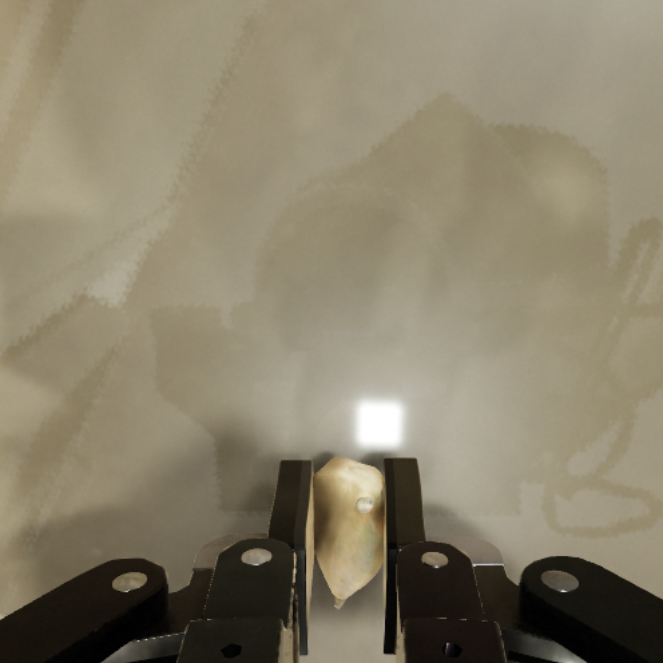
Prompt: Depth estimate for the spot at [519, 138], please. (in mm)
Response: It's roughly 165 millimetres from the lens.

Prompt: If I'm looking through this camera, how far away is the spot at [67, 161]? (in mm)
Response: The camera is 168 millimetres from the spot at [67, 161].

Prompt: depth of the spot at [137, 147]
(in mm)
Response: I'd estimate 167 millimetres.

Prompt: depth from camera for the spot at [87, 67]
(in mm)
Response: 163 millimetres, roughly.

